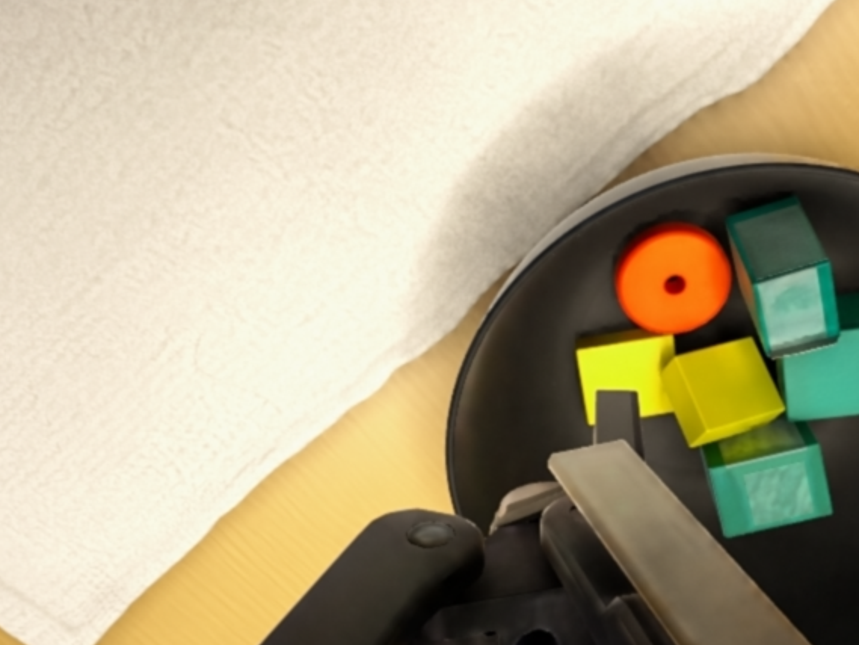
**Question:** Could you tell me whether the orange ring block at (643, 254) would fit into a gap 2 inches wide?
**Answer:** yes

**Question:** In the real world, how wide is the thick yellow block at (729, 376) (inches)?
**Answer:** roughly 1.3 inches

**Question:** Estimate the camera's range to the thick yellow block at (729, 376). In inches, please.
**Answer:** roughly 12.9 inches

